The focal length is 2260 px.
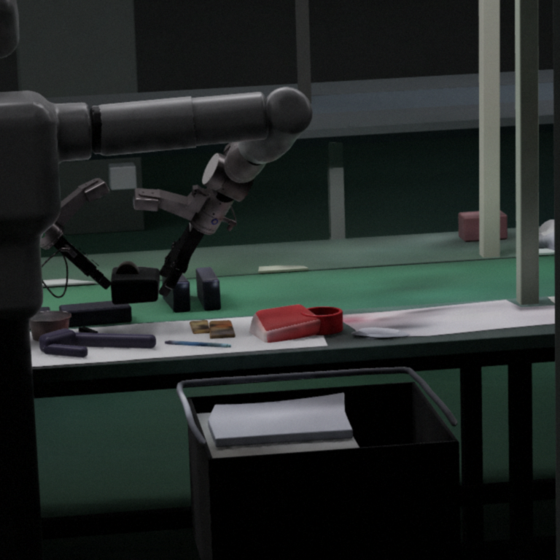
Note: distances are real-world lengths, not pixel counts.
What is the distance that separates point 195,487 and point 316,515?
33.0 centimetres

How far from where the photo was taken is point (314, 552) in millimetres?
3848

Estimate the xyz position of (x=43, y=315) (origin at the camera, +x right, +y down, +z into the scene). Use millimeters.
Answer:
(-456, 68, 4363)

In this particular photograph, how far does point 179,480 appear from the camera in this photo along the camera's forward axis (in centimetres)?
579.9

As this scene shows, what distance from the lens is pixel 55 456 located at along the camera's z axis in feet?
19.808

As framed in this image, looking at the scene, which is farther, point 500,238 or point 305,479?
point 500,238

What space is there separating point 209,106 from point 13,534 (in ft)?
2.740

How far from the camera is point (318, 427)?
397.4cm

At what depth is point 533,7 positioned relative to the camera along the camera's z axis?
4355 mm

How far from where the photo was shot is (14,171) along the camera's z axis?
151.15 inches

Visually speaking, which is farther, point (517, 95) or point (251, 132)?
point (517, 95)

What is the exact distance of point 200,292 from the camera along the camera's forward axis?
4.580m

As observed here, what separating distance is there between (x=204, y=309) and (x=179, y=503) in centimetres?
119.1

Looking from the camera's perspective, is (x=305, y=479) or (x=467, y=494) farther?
(x=467, y=494)

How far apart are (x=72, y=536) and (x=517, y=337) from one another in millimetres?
1199

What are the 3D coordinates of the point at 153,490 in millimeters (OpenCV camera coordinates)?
(-320, 532, 5725)

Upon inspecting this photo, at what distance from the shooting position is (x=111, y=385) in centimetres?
443.4
